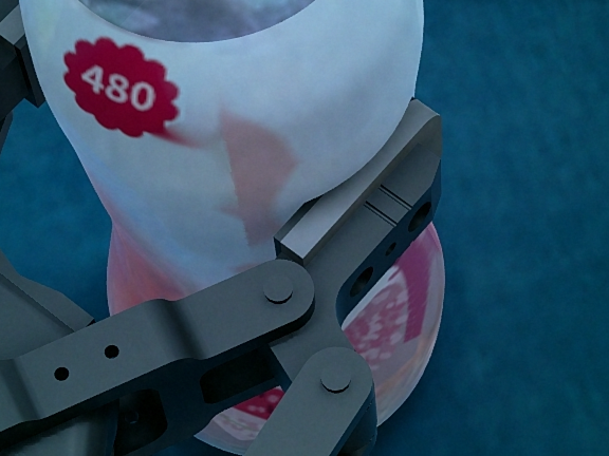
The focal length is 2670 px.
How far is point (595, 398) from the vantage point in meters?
0.57

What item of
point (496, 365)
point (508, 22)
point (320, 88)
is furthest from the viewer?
point (508, 22)

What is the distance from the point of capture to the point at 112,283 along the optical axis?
53.6 cm

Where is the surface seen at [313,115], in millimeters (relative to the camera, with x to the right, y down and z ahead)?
(1, -18, 432)

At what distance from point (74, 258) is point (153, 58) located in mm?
174

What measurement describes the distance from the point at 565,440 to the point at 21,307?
0.16m

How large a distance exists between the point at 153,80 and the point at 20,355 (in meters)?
0.06

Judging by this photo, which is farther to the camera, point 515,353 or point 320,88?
point 515,353

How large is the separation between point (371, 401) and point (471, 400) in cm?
12.8

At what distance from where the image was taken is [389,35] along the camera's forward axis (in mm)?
435

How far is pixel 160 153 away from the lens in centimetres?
43.7

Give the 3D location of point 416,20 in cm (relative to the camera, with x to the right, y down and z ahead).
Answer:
(1.9, -3.5, 44.7)

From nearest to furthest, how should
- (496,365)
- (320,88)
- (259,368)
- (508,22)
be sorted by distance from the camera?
(320,88) < (259,368) < (496,365) < (508,22)

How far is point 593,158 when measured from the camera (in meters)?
0.59

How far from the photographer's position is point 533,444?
0.56 m

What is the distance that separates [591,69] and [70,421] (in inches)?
8.06

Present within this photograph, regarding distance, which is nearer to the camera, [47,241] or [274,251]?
[274,251]

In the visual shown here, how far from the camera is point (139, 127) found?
432 millimetres

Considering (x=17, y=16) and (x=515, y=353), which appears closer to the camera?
(x=17, y=16)

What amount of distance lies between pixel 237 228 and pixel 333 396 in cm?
3.9

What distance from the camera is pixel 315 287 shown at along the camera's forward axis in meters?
0.45

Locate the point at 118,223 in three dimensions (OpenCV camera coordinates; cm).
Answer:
(-3.4, -0.1, 48.6)

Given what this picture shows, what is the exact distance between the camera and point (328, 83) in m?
0.43
